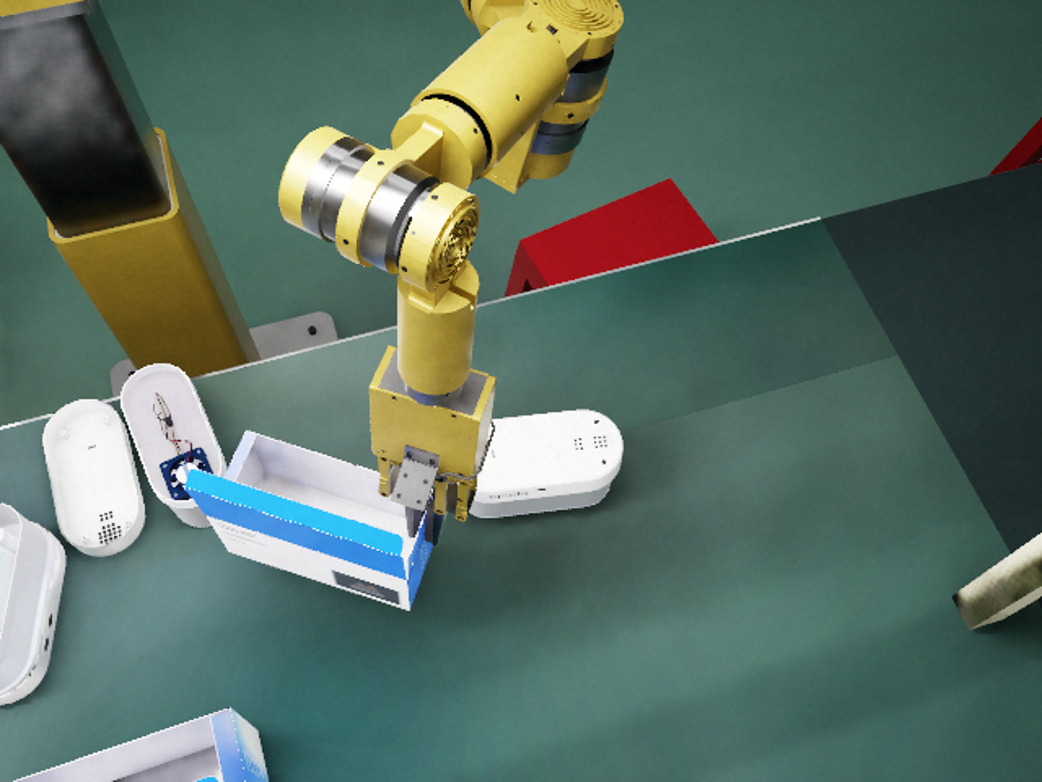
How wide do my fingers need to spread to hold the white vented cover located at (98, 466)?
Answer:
91 millimetres
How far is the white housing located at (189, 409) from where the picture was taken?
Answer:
It's about 1080 millimetres away.
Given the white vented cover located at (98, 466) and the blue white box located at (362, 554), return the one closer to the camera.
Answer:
The blue white box is closer to the camera.
